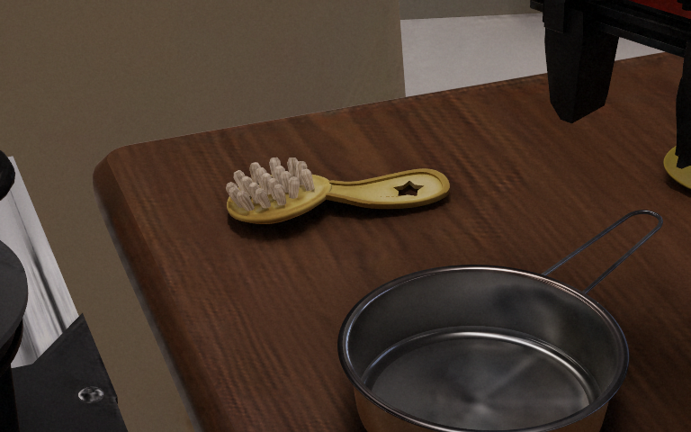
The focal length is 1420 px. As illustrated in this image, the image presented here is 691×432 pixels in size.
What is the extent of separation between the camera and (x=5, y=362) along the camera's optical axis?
15.59 inches

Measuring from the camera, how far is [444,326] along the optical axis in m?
0.562

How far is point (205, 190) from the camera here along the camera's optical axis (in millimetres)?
667

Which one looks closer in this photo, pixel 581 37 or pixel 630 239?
pixel 581 37

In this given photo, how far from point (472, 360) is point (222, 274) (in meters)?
0.120

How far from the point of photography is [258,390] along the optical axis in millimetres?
536

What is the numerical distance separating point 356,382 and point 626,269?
16.6 cm

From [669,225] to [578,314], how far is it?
0.118 meters

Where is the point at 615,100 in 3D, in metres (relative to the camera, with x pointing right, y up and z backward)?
(0.142, 0.061, -0.745)

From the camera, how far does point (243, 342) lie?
563mm

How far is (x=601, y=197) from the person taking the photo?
0.658 metres

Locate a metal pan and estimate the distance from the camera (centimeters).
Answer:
[504,365], 54.5 centimeters

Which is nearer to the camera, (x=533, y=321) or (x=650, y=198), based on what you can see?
(x=533, y=321)

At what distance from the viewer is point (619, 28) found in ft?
1.708

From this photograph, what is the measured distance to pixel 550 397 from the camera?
1.734ft

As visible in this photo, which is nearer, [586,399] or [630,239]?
[586,399]

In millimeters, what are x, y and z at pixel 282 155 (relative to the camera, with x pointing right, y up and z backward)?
(-31, 30, -696)

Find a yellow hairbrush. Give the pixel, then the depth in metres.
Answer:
(297,189), 0.639 metres

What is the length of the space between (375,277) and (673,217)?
0.472 feet
